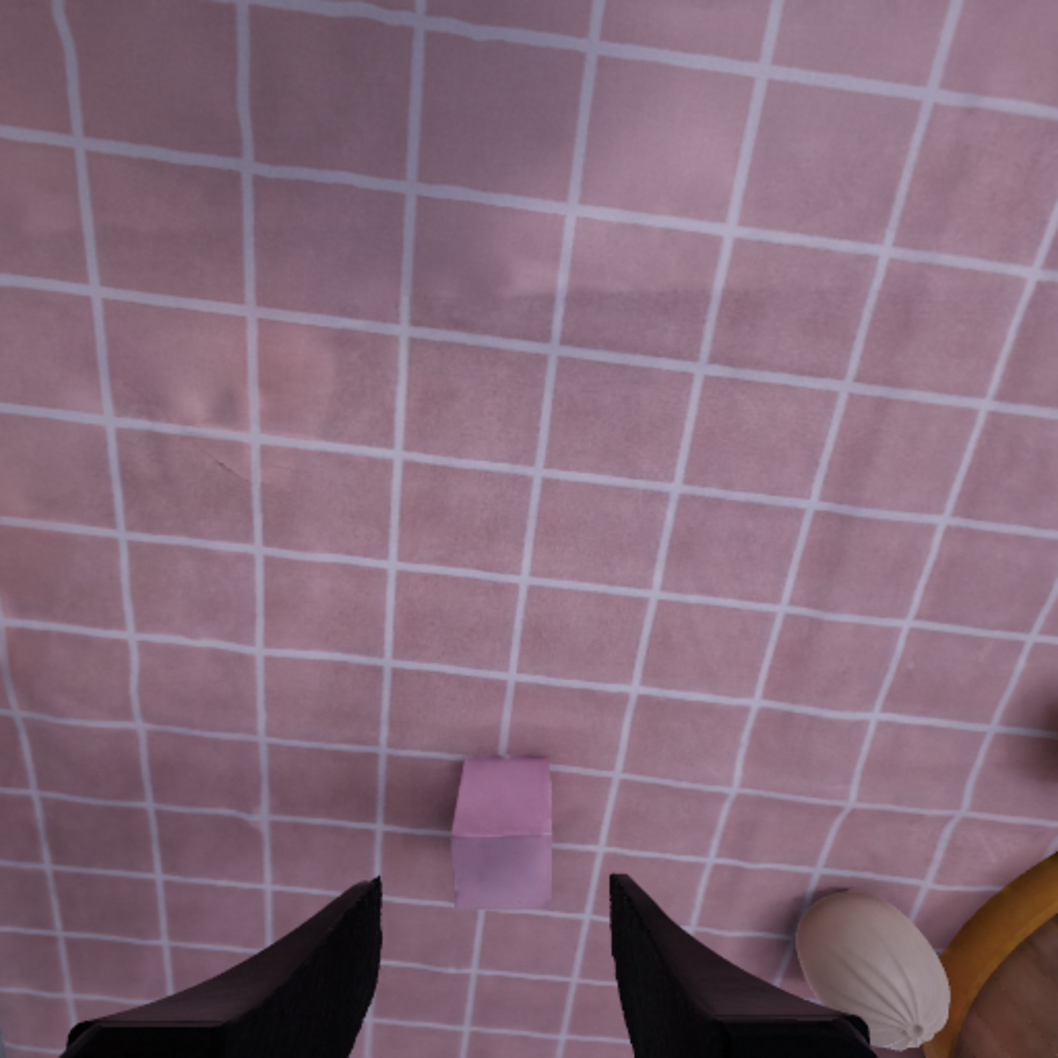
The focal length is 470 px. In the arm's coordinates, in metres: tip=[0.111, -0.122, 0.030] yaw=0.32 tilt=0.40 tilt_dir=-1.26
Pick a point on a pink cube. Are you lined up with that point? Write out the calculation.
Pink cube: pixel (501, 842)
Where the gripper would land: (508, 750)
Error right in the image ~ -0.001 m
Error up in the image ~ -0.006 m
Image right, in the arm's axes = (cos(yaw), sin(yaw)) = (cos(0.32), sin(0.32)) = (0.949, 0.315)
Image up, in the arm's axes = (-sin(yaw), cos(yaw)) = (-0.315, 0.949)
Move = error right * image right + error up * image up = -0.001 * (0.949, 0.315) + (-0.006) * (-0.315, 0.949) = (0.001, -0.006) m
Target = tip + move = (0.111, -0.122) + (0.001, -0.006) = (0.112, -0.128) m
Distance to move = sqrt(0.001**2 + (-0.006)**2) = 0.006 m
Lined up (within 0.02 m)? 0.006 < 0.02, so yes
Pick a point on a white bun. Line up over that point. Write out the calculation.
White bun: pixel (864, 937)
Where the gripper would land: (508, 750)
Error right in the image ~ 0.140 m
Error up in the image ~ -0.067 m
Image right, in the arm's axes = (cos(yaw), sin(yaw)) = (cos(0.32), sin(0.32)) = (0.949, 0.315)
Image up, in the arm's axes = (-sin(yaw), cos(yaw)) = (-0.315, 0.949)
Move = error right * image right + error up * image up = 0.140 * (0.949, 0.315) + (-0.067) * (-0.315, 0.949) = (0.154, -0.019) m
Target = tip + move = (0.111, -0.122) + (0.154, -0.019) = (0.265, -0.141) m
Distance to move = sqrt(0.154**2 + (-0.019)**2) = 0.155 m
Already lined up (within 0.02 m)? 0.155 >= 0.02, so no
